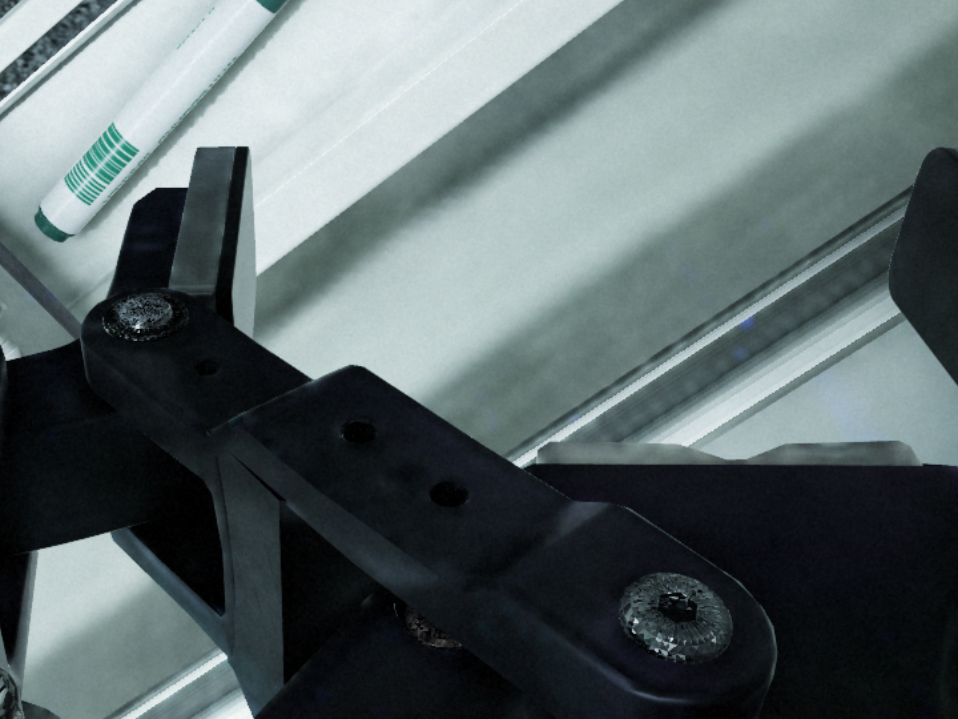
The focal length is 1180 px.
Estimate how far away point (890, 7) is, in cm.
71.8
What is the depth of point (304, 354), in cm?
88.7
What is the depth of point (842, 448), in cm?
9.7
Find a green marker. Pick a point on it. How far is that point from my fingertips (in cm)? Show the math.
Where the fingertips would meet: pixel (560, 171), depth ~ 16.4 cm
Green marker: pixel (89, 169), depth ~ 39.6 cm
Ahead = object depth - fingertip depth = 39.6 - 16.4 = 23.2 cm
Right of the fingertips ~ -11.4 cm
Down from the fingertips ~ -3.3 cm
Distance = sqrt(ahead**2 + right**2 + down**2) = sqrt(23.2**2 + (-11.4)**2 + (-3.3)**2) = 26.1 cm
